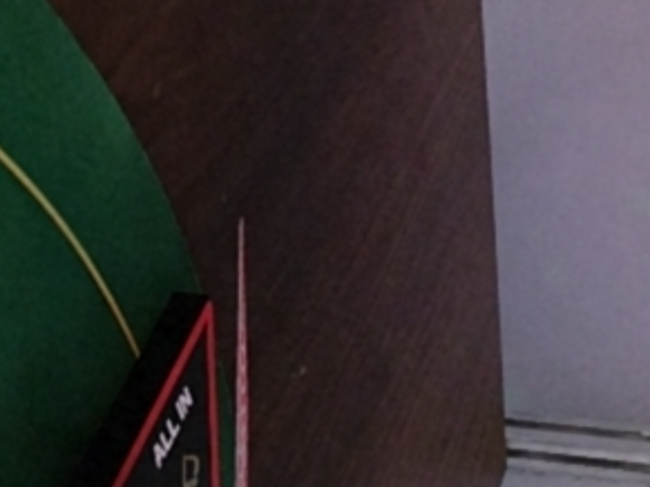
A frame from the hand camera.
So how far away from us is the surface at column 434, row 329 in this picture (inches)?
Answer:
around 23.3 in
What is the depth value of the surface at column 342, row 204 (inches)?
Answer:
around 18.0 in
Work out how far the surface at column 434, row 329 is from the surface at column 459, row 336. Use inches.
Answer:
around 2.0 in
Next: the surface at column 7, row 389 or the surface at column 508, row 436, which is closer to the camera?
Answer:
the surface at column 7, row 389
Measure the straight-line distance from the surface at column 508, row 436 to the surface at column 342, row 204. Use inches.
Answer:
around 16.7 in
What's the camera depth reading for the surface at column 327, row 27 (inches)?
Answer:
around 17.0 in
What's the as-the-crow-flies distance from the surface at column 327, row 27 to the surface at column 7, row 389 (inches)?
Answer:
around 8.4 in
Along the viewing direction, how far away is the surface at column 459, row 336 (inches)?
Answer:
around 25.2 in
